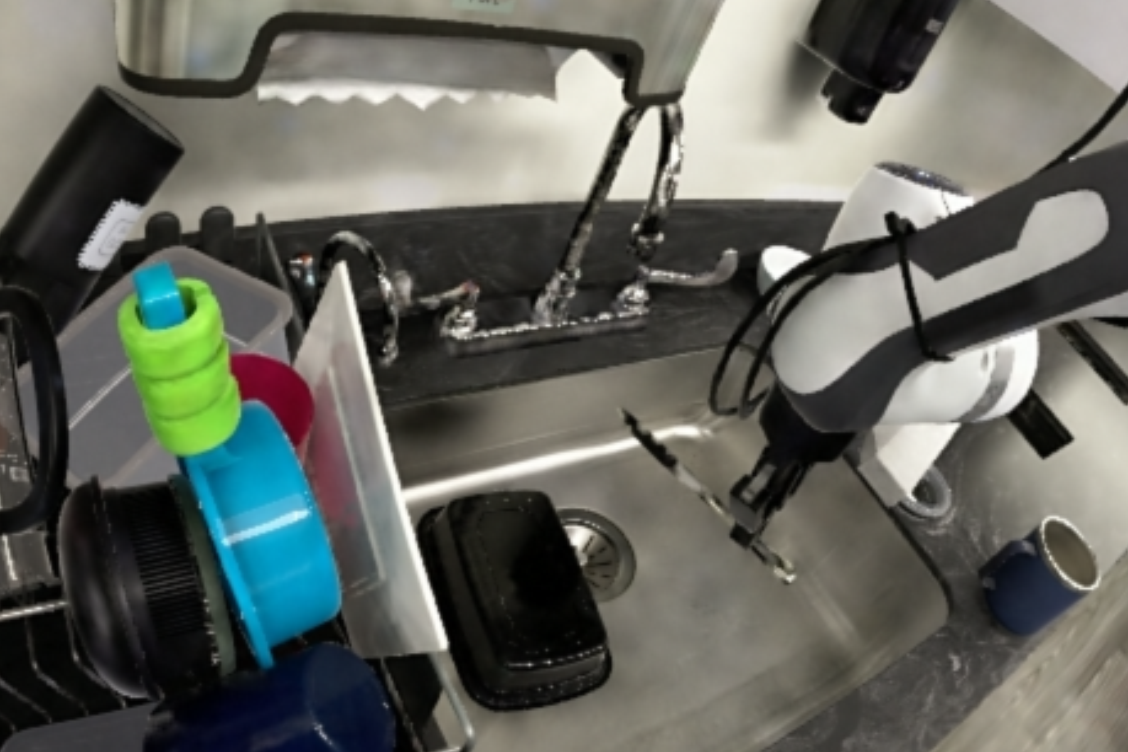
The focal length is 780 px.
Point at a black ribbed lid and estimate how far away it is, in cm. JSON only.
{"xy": [151, 630], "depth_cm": 27.5}
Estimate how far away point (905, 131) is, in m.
0.961
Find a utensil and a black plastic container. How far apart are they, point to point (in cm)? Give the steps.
Utensil: at (674, 465), depth: about 71.1 cm
Black plastic container: at (500, 598), depth: about 66.7 cm
Gap across the image: about 19.4 cm
Depth gap = 71.1 - 66.7 = 4.4 cm
Distance = sqrt(gap across the image^2 + depth gap^2) = sqrt(19.4^2 + 4.4^2) = 19.9 cm
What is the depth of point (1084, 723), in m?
1.808
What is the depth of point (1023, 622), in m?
0.681
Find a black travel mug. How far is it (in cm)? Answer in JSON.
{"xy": [94, 151], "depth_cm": 37.2}
